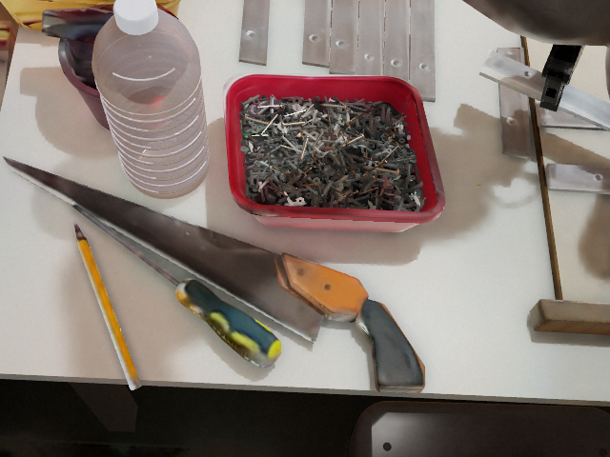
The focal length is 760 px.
(1) What's the range from the camera to the orange handled hand saw at (284, 293)?
Solution: 729 millimeters.
(2) Taking 500 millimeters as the threshold, is the flat metal bar at (424, 39) beyond it from the camera? Answer yes or no.
Solution: Yes.
(3) Is it more than 2200 millimeters from the camera to the spot at (313, 3)? Answer yes or no.
Solution: No.
(4) What's the distance to the single loose metal bar at (511, 72) from the camera position?
Solution: 777 millimeters.
(5) Give me the depth of the spot at (259, 143).
Solution: 766 millimeters.
